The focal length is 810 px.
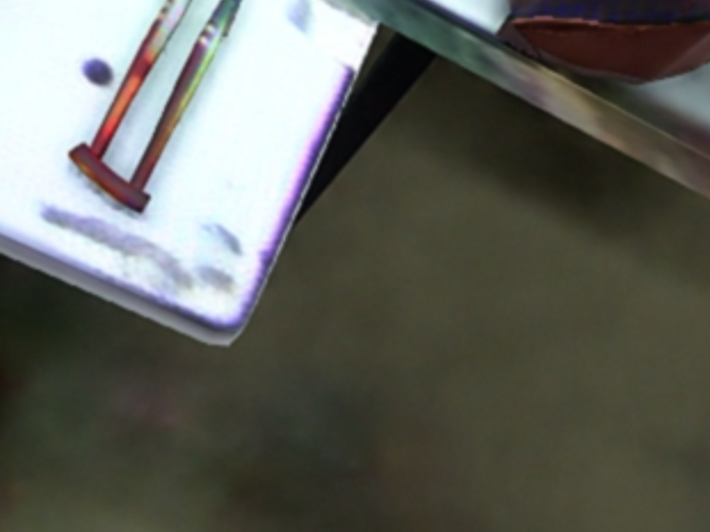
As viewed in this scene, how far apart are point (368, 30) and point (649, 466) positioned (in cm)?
118.5

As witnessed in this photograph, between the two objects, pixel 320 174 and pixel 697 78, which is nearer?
pixel 697 78

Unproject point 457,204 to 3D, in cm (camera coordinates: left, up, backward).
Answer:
(-17.0, 10.4, -136.7)

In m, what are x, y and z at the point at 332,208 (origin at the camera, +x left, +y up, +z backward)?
(0.038, 0.092, -1.296)

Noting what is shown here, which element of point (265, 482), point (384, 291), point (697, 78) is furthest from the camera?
point (384, 291)

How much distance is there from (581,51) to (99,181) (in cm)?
20.3

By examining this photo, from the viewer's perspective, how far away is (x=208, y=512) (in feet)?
3.716

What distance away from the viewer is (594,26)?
12.67 inches

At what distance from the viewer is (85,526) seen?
1.080 metres

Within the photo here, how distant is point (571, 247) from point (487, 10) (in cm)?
110.9

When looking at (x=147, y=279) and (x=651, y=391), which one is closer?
(x=147, y=279)

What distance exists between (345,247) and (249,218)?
963mm

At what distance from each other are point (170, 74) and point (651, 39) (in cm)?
19.3

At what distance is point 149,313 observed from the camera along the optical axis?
32.6 cm

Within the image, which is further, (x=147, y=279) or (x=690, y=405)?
(x=690, y=405)

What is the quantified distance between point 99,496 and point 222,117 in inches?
35.39

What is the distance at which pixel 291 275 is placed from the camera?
1249 millimetres

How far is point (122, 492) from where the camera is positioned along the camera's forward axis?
43.46 inches

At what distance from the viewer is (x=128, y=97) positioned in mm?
313

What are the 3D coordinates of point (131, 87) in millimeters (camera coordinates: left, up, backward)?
(89, 70, -313)

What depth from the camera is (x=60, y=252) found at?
299 millimetres

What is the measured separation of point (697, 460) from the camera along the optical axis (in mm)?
1391

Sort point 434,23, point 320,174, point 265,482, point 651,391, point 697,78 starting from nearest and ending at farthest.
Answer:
point 434,23 → point 697,78 → point 320,174 → point 265,482 → point 651,391
